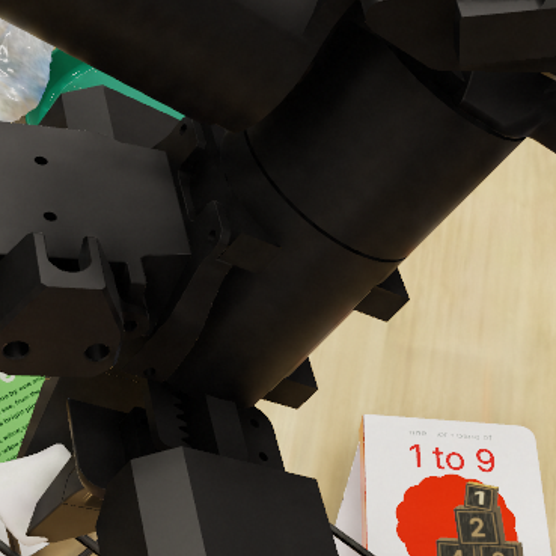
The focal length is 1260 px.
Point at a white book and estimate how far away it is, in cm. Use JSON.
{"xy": [421, 504], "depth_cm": 60.2}
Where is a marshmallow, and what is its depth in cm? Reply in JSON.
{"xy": [38, 472], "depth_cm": 38.4}
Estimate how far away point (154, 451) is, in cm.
34.0
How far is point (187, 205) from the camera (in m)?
0.320
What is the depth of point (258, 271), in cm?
31.6
